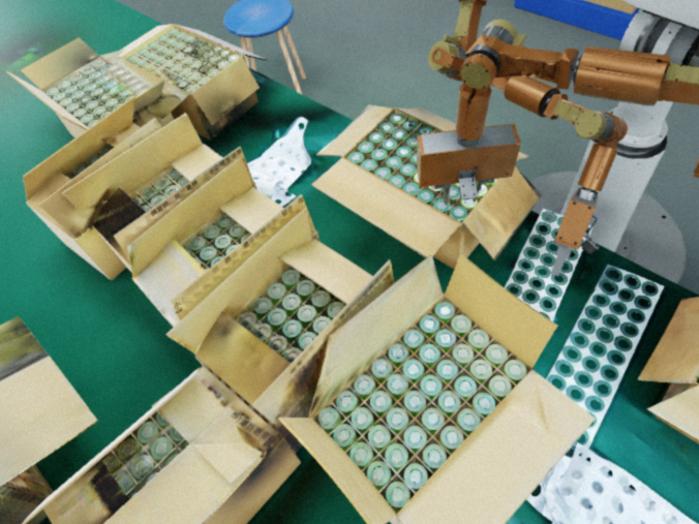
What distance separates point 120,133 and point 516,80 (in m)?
0.877

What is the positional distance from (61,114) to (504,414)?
42.89 inches

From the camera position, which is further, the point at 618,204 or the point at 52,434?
the point at 618,204

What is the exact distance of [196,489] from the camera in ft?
2.405

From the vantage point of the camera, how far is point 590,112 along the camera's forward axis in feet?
2.849

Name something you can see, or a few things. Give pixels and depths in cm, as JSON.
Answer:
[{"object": "battery cells", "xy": [414, 341], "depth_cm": 83.3}, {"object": "packed carton", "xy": [247, 455], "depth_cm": 75.0}]

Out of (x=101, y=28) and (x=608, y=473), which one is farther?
(x=101, y=28)

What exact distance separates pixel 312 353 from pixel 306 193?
568 millimetres

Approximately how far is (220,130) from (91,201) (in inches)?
18.30

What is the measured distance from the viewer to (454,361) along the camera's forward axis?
80.8 cm

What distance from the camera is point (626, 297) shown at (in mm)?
997

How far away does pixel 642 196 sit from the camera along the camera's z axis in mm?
1617

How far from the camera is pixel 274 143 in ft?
4.257

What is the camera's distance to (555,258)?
105.8 centimetres

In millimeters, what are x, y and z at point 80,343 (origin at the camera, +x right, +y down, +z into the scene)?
(-553, 166, 1071)

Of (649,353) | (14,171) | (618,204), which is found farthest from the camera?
(14,171)

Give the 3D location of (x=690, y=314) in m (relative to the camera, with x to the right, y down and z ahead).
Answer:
(0.568, 0.086, 0.858)

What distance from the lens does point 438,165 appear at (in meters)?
0.821
